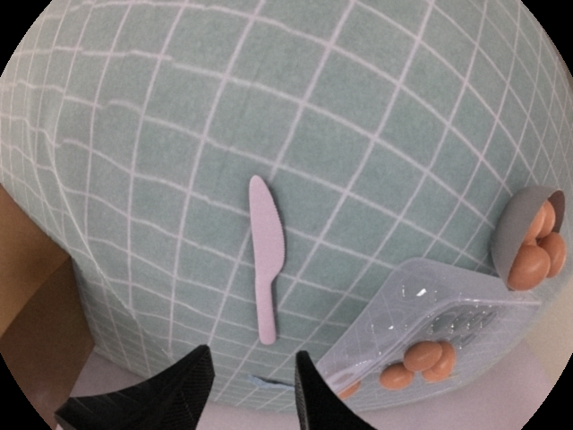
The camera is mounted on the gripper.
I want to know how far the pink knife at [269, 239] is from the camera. 5.7 inches
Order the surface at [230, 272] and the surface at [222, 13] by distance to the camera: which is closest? the surface at [222, 13]
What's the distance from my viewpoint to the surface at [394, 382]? 8.1 inches
